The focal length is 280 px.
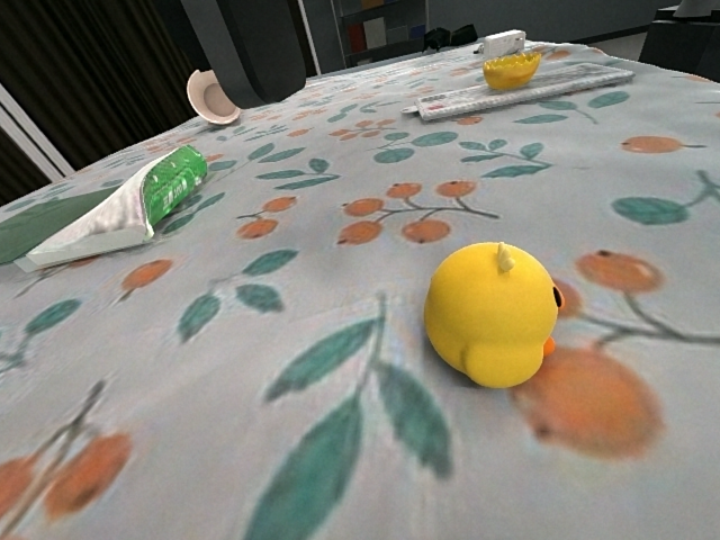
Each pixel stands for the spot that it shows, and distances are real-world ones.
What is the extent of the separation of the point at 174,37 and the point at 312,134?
28.4cm

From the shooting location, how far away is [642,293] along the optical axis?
3.16 inches

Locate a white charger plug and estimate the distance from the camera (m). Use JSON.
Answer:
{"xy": [510, 44], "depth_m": 0.400}

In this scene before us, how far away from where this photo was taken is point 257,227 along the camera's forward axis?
165mm

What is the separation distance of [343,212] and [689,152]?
169mm

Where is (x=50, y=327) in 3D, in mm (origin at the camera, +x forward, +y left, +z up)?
(136, 142, -27)

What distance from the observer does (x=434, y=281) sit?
6.9 cm

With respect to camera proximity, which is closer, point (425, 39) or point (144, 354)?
point (144, 354)

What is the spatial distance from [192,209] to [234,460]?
191 mm

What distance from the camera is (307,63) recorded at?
62.27 inches

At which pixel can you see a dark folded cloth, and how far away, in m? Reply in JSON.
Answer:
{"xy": [468, 35], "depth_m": 0.665}

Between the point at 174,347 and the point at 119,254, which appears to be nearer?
the point at 174,347

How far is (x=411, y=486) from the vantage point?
0.197ft

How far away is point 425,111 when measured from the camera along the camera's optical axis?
10.03 inches

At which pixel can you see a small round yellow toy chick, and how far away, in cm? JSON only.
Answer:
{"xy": [489, 317], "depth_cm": 5.6}

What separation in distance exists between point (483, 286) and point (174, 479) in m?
0.09

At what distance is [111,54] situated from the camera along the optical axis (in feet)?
2.32

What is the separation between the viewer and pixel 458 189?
15.1 centimetres

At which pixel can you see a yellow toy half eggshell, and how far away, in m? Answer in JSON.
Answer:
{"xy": [500, 70], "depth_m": 0.240}

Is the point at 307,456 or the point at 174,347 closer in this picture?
the point at 307,456

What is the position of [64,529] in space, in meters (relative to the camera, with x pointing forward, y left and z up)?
(0.070, 0.069, -0.061)
